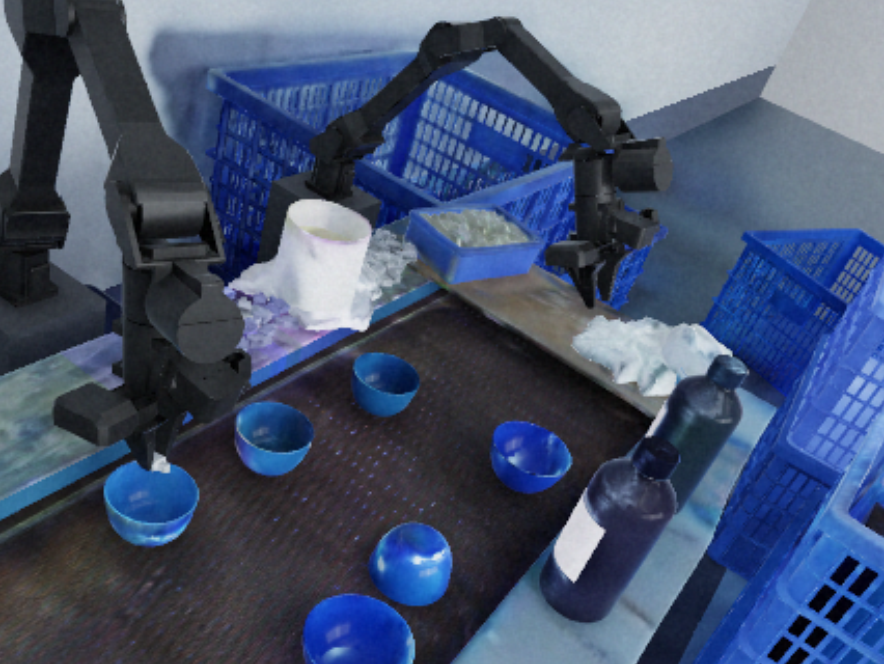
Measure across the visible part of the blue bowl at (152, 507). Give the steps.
Real span ~ 8.6 cm
Edges: (105, 503), (196, 503)
Apparent span = 196 - 105 = 91 px
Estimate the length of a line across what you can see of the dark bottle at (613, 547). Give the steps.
Real span ~ 8.3 cm
Edges: (568, 521), (642, 563)
Apparent span = sqrt((642 - 568)**2 + (563 - 521)**2) = 85 px
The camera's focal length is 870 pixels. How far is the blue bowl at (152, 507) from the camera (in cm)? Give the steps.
Depth = focal length * real span / apparent span = 870 * 8.6 / 91 = 82.2 cm
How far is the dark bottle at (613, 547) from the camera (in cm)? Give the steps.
Depth = focal length * real span / apparent span = 870 * 8.3 / 85 = 85.0 cm
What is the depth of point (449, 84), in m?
2.336
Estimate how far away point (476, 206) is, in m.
1.488
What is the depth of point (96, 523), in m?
0.863
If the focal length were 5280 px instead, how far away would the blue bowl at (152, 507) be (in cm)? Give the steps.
Depth = focal length * real span / apparent span = 5280 * 8.6 / 91 = 499.0 cm
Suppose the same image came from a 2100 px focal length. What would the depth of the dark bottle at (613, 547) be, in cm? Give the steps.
Depth = focal length * real span / apparent span = 2100 * 8.3 / 85 = 205.1 cm
